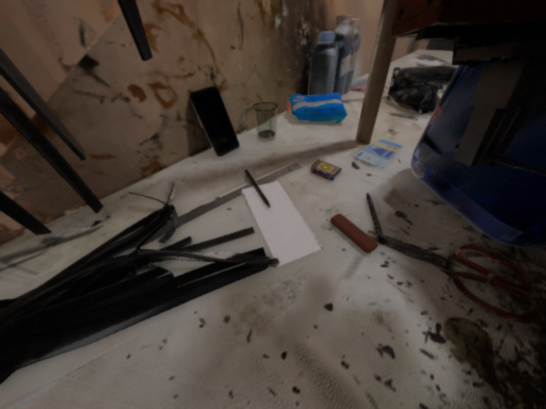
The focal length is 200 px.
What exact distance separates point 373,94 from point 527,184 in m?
0.319

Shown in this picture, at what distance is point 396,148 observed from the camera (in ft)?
1.667

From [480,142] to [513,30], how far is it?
0.064m

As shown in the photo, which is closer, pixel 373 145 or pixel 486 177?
pixel 486 177

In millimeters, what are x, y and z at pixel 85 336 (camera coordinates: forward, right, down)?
(228, -215, 151)

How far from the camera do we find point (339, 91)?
769mm

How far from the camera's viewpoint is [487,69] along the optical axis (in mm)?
131

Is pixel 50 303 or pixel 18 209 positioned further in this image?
pixel 18 209

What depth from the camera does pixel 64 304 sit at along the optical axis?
9.20 inches

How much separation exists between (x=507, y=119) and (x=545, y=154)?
17.6 centimetres

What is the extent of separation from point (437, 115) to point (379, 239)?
0.240m

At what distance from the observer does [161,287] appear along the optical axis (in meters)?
0.265

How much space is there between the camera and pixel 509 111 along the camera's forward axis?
13.3 cm

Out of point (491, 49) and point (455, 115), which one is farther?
point (455, 115)

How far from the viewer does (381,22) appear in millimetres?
382

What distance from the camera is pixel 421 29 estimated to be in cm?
10.5

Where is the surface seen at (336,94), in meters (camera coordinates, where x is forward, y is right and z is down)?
(0.656, 0.210, -0.365)
